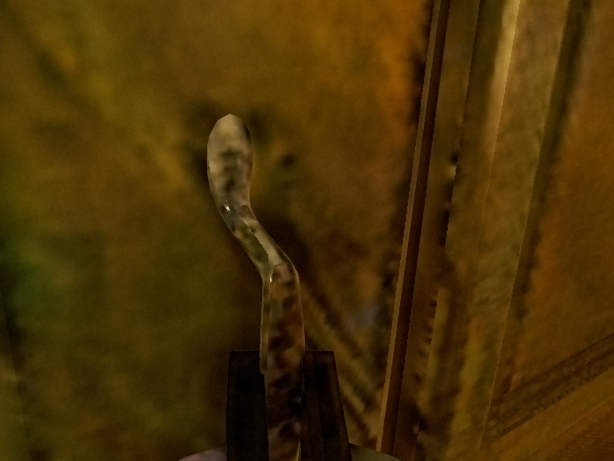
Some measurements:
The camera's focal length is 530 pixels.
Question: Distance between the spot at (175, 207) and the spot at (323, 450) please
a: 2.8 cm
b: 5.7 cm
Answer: b

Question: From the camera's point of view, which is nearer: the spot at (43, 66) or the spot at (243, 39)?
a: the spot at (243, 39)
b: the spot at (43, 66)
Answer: b

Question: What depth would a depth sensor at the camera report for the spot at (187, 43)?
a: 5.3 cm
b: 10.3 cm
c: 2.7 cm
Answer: b

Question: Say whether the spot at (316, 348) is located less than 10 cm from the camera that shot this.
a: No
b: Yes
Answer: a

